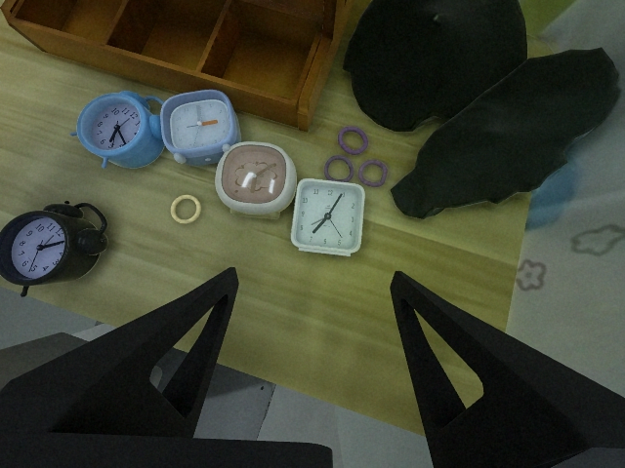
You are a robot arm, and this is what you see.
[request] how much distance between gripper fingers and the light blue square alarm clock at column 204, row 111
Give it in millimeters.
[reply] 272 millimeters.
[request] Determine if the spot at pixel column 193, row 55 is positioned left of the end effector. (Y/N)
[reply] Y.
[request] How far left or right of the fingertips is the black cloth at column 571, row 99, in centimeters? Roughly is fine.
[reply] Right by 30 centimeters.
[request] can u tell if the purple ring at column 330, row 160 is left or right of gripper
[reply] Right.
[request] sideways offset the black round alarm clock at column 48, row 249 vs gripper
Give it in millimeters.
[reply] Left by 306 millimeters.
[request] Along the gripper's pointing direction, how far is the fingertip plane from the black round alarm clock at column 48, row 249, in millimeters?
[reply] 94 millimeters.
